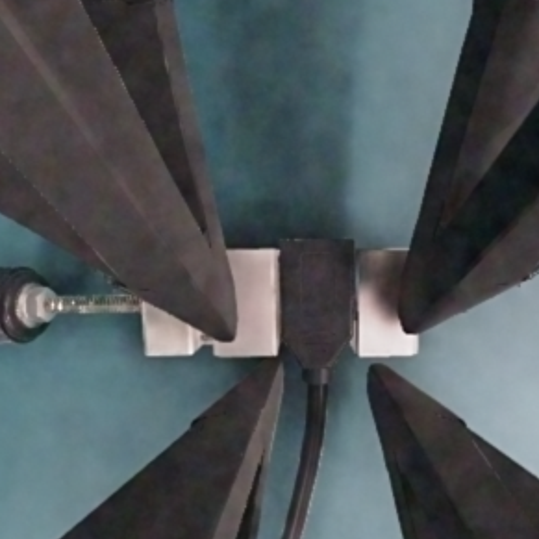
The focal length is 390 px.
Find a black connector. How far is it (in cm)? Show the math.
Pixel: (308, 276)
Opposite edges: (317, 238), (317, 385)
Span in pixels = 385 − 238 = 147 px
True span ≈ 3.4 cm
Depth = focal length × true span / span in pixels = 390 × 3.4 / 147 = 9.0 cm
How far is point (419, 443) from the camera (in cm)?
6.6
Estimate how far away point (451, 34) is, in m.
0.105
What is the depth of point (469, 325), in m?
0.112
